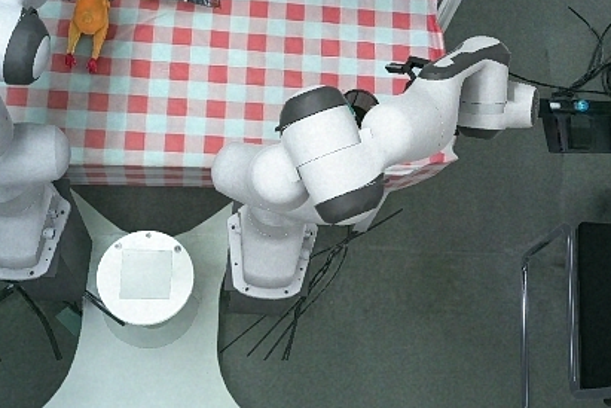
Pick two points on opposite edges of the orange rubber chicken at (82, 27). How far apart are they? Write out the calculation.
Physical span ≈ 7.7 cm
Endpoints: (69, 23), (106, 34)
Span in pixels = sqrt((106 - 69)^2 + (34 - 23)^2) = 39 px
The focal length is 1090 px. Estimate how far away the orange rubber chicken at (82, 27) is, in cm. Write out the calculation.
Distance = focal length * physical span / span in pixels = 1090 * 7.7 / 39 = 215.2 cm
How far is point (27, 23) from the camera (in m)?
1.604
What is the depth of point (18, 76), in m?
1.599
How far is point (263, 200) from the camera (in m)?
1.701
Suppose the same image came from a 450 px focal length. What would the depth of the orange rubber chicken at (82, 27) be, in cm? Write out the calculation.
Distance = focal length * physical span / span in pixels = 450 * 7.7 / 39 = 88.8 cm
